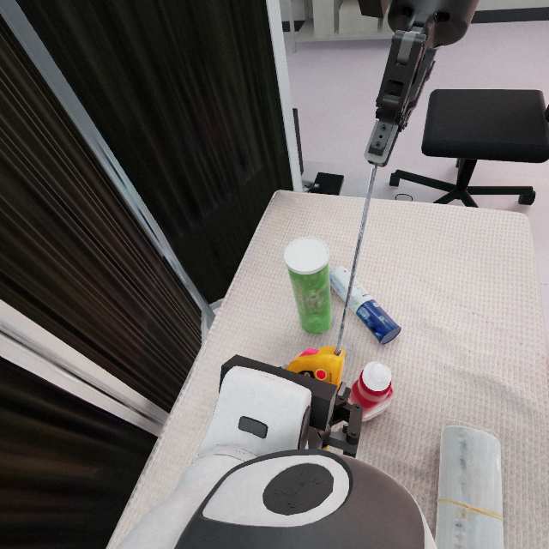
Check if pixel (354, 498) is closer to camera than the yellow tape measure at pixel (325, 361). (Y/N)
Y
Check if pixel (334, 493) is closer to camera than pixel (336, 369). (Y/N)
Y
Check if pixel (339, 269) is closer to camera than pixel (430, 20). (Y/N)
N
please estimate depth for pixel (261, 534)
Roughly 0.132m from the viewpoint.
